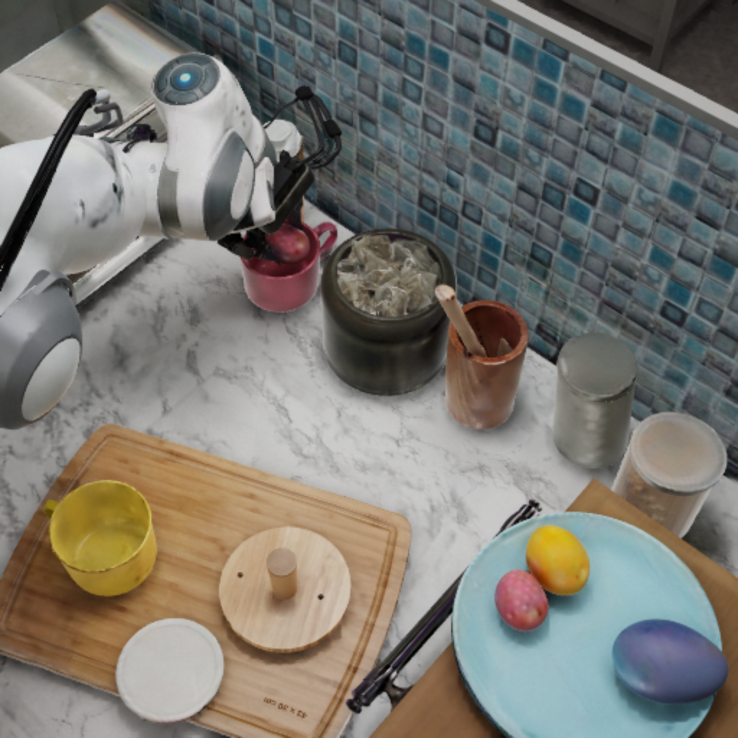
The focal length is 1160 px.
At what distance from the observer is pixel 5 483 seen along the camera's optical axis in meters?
1.38

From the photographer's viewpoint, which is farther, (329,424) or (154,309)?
(154,309)

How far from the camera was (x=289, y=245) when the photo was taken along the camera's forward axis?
147.5 centimetres

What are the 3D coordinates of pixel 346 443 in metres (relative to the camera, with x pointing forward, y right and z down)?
(1.419, -0.027, 0.091)

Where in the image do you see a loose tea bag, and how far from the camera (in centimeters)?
(421, 258), 139.4 centimeters

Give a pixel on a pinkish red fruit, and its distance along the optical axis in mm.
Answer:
[521, 593], 1114 mm

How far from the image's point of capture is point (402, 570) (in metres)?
1.30

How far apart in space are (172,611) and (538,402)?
516mm

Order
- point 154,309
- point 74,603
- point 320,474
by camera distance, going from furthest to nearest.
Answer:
point 154,309, point 320,474, point 74,603

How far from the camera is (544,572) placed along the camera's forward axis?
1129mm

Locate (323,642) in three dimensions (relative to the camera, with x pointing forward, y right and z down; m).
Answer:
(1.253, -0.049, 0.295)

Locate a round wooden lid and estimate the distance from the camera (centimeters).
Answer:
[291, 580], 121.9 centimeters

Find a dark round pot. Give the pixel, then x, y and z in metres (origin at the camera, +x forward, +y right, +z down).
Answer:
(404, 340), at (1.356, 0.041, -0.033)

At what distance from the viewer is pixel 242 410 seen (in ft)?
4.74

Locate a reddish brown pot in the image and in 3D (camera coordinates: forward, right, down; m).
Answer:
(486, 388), at (1.346, 0.136, 0.023)

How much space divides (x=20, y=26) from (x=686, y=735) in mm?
1366

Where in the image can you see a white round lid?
(183, 678)

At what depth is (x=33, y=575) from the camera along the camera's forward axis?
1295 millimetres

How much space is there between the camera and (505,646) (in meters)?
1.13

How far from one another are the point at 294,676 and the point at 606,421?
445 millimetres

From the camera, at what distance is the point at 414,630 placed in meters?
1.19

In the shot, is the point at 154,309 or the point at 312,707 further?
the point at 154,309

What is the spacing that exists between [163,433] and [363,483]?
0.26 metres
